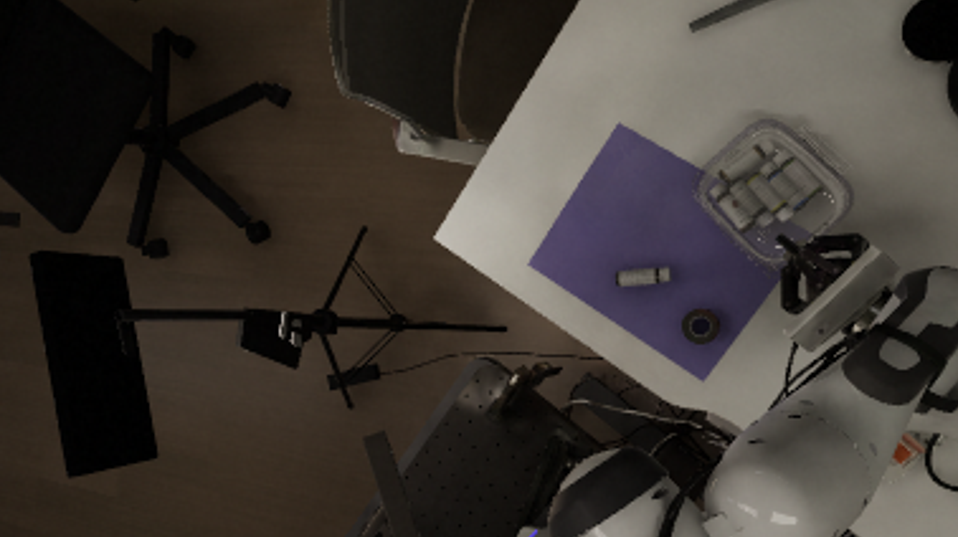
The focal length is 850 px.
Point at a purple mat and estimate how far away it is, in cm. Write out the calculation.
Position in the image: (632, 219)
Edge pixels: (574, 190), (754, 311)
Apparent size = √((754 − 574)² + (311 − 190)²) = 217 px
Physical size ≈ 32.5 cm
Depth = focal length × physical size ÷ apparent size = 850 × 32.5 ÷ 217 = 127.3 cm
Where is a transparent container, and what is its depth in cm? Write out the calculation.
Position in the image: (761, 168)
Edge pixels: (727, 239), (824, 142)
Apparent size = √((824 − 727)² + (239 − 142)²) = 137 px
Physical size ≈ 17.8 cm
Depth = focal length × physical size ÷ apparent size = 850 × 17.8 ÷ 137 = 110.4 cm
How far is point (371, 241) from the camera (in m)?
2.31
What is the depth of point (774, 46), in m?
1.21
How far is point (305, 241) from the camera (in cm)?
239.9
